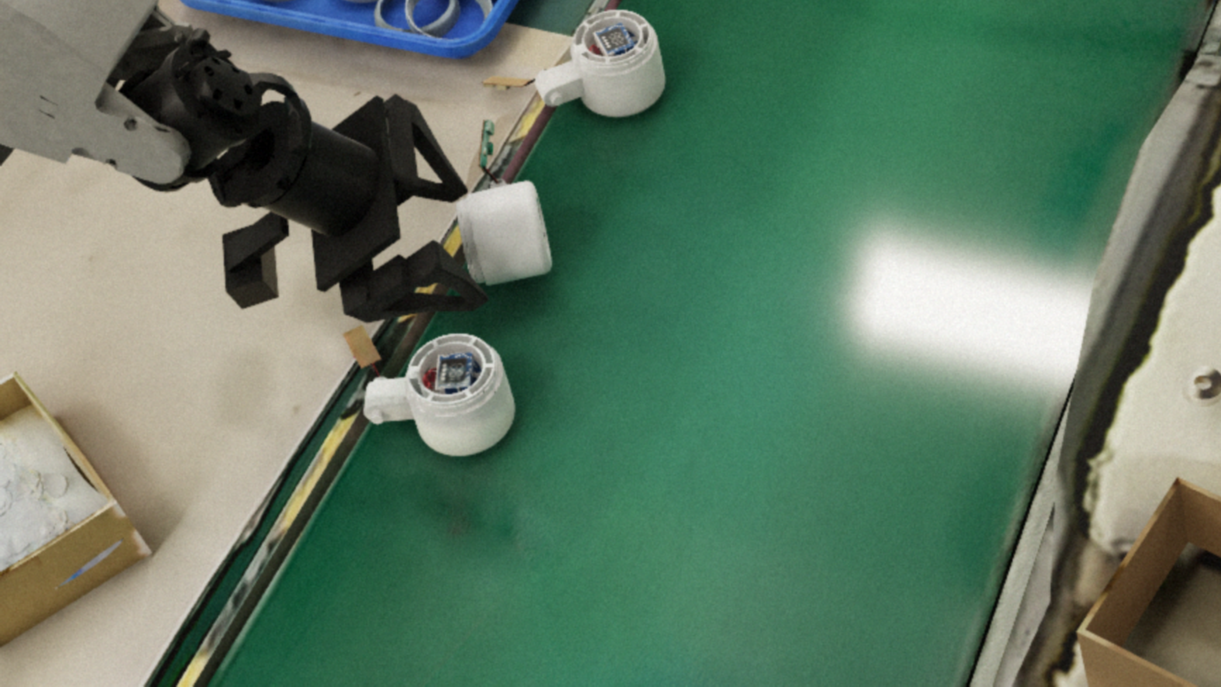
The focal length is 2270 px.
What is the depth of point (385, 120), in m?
1.34
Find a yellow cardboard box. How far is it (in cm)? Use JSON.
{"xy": [62, 559], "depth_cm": 125.4}
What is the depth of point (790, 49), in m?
1.53
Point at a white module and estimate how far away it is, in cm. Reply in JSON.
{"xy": [513, 248], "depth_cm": 137.8}
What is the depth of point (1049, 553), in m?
1.23
